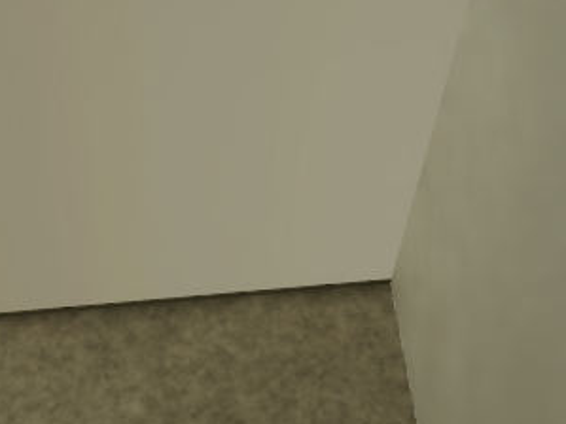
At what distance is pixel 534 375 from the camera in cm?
242.9

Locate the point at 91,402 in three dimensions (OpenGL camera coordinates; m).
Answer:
(-0.497, -0.496, -3.486)

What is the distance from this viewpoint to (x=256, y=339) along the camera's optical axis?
11.834 ft

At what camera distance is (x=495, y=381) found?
270.6cm

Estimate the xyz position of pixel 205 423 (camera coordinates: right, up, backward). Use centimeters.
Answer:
(-20.2, -55.1, -347.4)

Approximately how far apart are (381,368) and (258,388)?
1.116 ft

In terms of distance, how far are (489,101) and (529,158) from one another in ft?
0.852

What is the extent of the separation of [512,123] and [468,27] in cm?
33.3

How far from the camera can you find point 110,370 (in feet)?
11.600

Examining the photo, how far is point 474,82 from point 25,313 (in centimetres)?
150.8

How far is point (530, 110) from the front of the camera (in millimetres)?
2329

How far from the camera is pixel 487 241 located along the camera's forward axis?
105.53 inches

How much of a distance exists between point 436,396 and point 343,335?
446 millimetres

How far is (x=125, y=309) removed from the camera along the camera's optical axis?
3631mm

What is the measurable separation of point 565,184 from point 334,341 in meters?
1.531

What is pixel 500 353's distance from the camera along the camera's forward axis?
2.647 meters

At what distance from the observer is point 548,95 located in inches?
87.77

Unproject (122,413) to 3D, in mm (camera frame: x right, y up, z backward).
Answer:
(-418, -525, -3474)
